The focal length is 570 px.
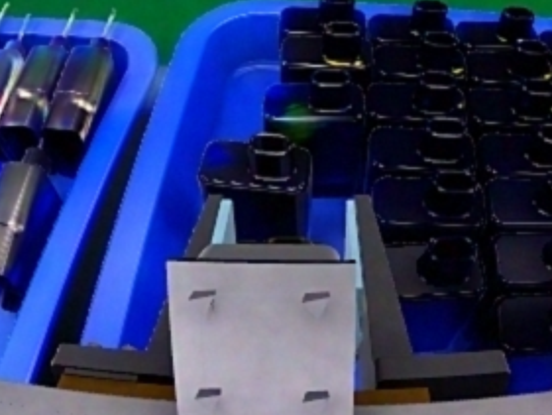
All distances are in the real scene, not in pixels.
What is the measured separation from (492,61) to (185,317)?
0.708ft

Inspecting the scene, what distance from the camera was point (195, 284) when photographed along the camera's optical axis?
82mm

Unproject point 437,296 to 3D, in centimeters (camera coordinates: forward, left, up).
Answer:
(18.6, -5.3, -3.0)

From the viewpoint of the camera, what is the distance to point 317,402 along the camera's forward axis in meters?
0.082

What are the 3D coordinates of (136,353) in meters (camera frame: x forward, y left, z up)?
(0.114, 0.029, -0.030)

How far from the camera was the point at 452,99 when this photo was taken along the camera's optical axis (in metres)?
0.226

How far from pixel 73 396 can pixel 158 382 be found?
0.018m

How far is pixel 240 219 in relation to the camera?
233 millimetres

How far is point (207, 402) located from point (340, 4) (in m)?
0.214

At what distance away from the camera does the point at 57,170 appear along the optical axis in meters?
0.285

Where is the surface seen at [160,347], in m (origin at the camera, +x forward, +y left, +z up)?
(0.120, 0.025, -0.030)

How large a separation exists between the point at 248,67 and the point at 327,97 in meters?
0.116

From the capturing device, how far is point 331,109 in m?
0.233

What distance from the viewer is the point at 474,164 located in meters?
0.215

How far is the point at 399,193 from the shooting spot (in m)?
0.209

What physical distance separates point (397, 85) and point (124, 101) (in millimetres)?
134

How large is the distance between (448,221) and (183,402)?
0.463ft

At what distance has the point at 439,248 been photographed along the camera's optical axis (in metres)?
0.186
